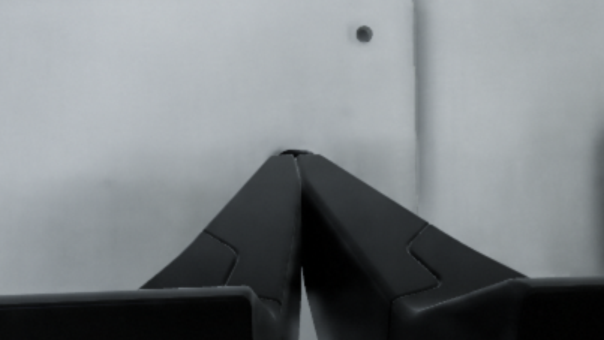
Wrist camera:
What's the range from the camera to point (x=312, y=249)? 0.094 m
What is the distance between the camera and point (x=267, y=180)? 0.096 m
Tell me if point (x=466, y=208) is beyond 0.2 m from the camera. no
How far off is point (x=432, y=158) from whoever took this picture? 0.148 m
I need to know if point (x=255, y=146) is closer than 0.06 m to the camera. no
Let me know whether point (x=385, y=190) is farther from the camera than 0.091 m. yes
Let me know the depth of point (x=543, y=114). 0.150 m
